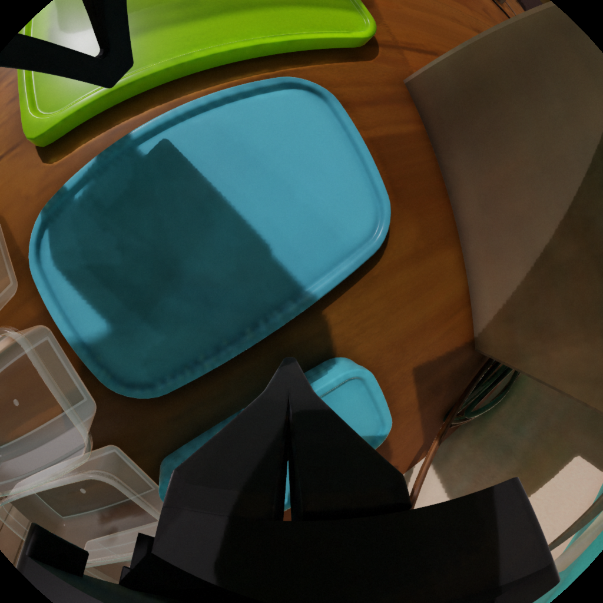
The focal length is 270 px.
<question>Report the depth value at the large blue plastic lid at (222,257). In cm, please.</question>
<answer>11.9 centimeters.</answer>
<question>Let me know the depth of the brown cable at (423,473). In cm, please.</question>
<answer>15.9 centimeters.</answer>
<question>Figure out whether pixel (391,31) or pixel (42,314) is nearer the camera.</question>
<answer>Pixel (42,314).</answer>
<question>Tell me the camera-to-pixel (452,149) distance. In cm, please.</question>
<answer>14.5 centimeters.</answer>
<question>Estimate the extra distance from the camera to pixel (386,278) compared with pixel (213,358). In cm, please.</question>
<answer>3.7 centimeters.</answer>
